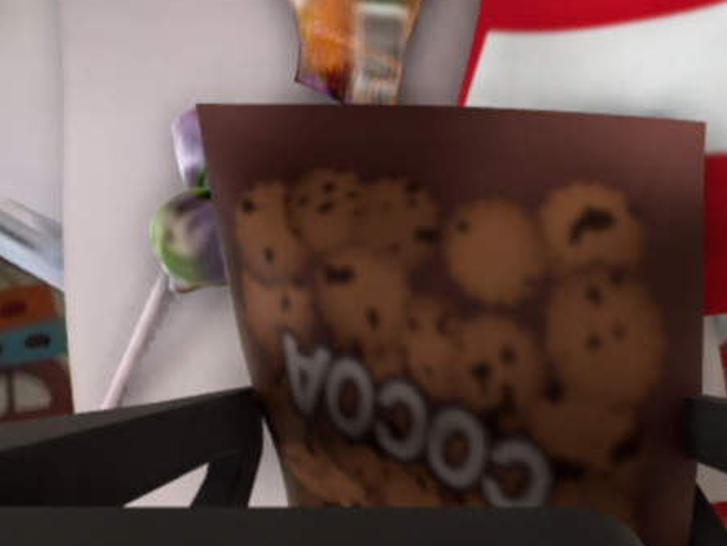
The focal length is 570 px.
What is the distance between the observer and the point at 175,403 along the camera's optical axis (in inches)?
3.48

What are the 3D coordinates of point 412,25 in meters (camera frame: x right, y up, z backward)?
(0.013, 0.066, -0.145)

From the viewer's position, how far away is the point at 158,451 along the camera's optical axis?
7.9 cm

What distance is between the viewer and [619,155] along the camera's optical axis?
99mm

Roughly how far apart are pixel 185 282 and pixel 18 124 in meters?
0.070

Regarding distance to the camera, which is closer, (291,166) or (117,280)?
(291,166)

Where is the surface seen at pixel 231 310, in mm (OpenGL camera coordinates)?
(-35, -9, -158)

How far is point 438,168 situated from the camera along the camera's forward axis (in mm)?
100

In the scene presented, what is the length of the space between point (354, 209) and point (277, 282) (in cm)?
1.8

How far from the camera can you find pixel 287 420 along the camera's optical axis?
102 millimetres

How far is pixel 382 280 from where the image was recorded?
0.298 ft

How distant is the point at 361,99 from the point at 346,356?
83mm

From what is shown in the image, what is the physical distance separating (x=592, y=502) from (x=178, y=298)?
0.377 feet

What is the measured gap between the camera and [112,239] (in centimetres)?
16.1

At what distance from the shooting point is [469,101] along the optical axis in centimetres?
14.2

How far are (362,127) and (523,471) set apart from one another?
2.58 inches

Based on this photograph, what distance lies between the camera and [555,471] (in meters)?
0.085

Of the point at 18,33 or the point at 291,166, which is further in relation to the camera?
the point at 18,33

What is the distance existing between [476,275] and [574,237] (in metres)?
0.019

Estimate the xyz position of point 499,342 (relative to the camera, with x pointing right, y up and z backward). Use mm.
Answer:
(21, -10, -86)
